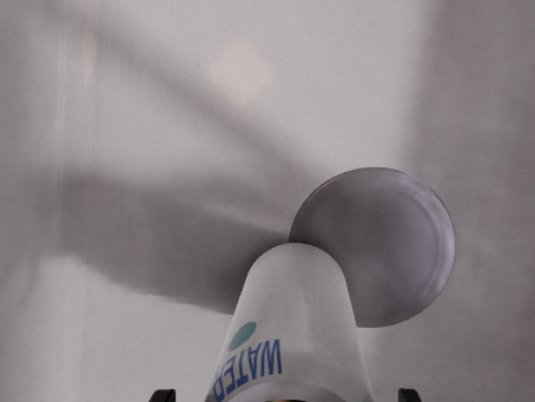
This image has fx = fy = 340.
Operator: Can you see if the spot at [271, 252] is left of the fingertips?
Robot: yes
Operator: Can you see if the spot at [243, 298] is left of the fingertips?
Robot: yes
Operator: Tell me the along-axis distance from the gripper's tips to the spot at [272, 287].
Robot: 2.4 centimetres
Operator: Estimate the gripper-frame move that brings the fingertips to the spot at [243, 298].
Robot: 2.4 centimetres to the left, 2.1 centimetres up, 3.3 centimetres forward
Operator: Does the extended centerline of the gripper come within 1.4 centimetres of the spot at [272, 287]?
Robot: no
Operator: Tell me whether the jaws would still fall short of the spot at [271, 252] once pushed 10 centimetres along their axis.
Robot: no
